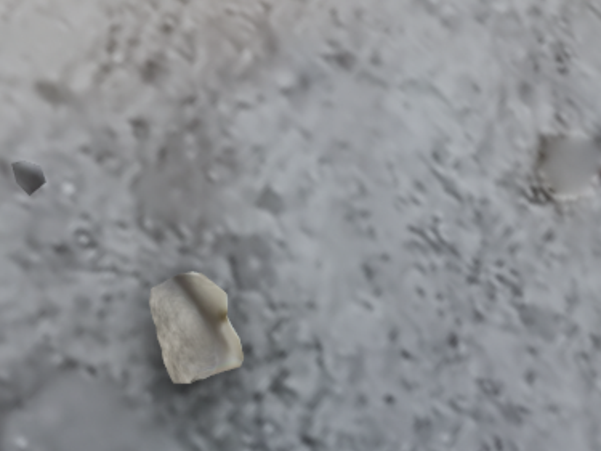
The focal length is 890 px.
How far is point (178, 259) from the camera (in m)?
0.369
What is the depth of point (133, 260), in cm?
36.6
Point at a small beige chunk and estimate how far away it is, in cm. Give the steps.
Position in the image: (191, 337)
Endpoints: (179, 274), (209, 377)
Size in the image = sqrt((209 - 179)^2 + (377 - 274)^2) = 107 px
True size: about 4.0 cm
Depth = focal length * true size / size in the image = 890 * 4.0 / 107 = 33.3 cm
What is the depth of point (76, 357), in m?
0.349
